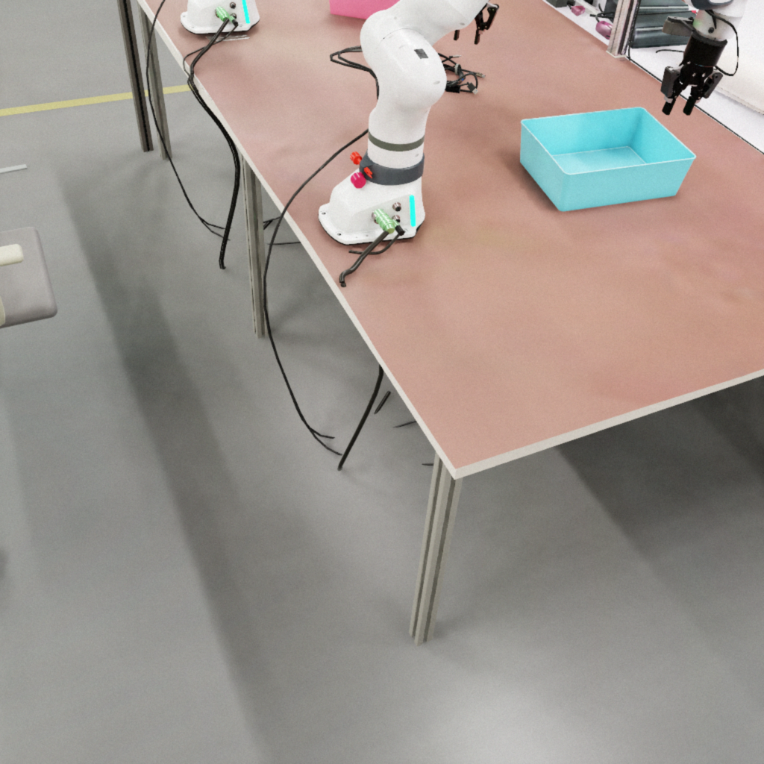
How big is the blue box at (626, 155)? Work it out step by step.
Physical size ~ 36.3 cm
Opposite edges: (524, 167), (689, 149)
Size in pixels = sqrt((689 - 524)**2 + (167 - 149)**2) = 166 px
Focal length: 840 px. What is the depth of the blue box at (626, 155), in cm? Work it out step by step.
Depth = focal length * physical size / size in pixels = 840 * 36.3 / 166 = 183.7 cm
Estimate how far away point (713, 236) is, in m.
1.790
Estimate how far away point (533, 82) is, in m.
2.277
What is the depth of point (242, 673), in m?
1.796
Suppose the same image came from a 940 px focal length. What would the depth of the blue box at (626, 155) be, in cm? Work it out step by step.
Depth = focal length * physical size / size in pixels = 940 * 36.3 / 166 = 205.6 cm
